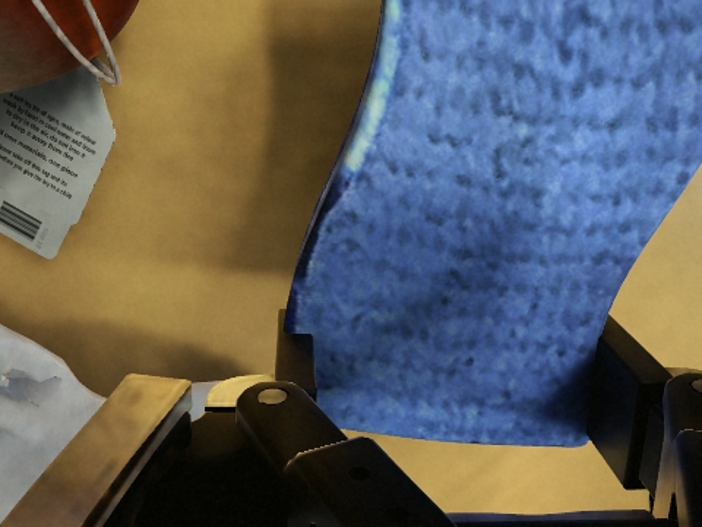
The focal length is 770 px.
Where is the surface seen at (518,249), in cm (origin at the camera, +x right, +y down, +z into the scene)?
(3.1, -0.3, 14.4)

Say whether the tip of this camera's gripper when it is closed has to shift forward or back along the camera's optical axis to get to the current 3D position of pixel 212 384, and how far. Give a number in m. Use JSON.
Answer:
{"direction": "forward", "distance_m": 0.029}

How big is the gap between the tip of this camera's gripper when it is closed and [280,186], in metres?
0.062

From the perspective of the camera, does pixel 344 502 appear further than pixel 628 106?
No

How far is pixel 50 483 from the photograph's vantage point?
0.302 feet

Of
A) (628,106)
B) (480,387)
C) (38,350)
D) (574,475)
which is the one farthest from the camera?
(574,475)

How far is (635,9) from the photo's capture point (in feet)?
0.428

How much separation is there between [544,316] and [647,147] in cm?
3.6

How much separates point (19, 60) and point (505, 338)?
0.106 m

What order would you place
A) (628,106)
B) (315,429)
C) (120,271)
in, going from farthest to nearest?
(120,271) → (628,106) → (315,429)

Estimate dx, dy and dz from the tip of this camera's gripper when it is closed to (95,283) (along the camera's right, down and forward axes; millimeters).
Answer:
(-91, -11, 42)

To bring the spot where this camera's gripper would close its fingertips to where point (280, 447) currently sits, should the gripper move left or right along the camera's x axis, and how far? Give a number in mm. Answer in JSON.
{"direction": "left", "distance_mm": 28}

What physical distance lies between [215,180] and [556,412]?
10.5 cm

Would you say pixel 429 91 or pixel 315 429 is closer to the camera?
pixel 315 429

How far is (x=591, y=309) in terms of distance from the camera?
148 millimetres

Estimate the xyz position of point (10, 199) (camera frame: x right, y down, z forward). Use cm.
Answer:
(-9.2, -1.7, 20.3)

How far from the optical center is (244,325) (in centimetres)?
21.9

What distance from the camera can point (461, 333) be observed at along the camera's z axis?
0.150m

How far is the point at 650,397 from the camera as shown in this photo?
135 millimetres

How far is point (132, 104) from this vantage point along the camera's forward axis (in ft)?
0.651

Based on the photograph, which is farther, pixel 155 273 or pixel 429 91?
pixel 155 273

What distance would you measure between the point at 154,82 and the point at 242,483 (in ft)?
0.388

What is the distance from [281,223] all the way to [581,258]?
0.090 m

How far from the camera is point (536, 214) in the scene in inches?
5.56

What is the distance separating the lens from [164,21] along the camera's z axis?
0.191m

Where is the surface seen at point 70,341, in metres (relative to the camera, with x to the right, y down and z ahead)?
(-0.082, 0.023, 0.221)

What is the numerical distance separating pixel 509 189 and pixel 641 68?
0.029 m
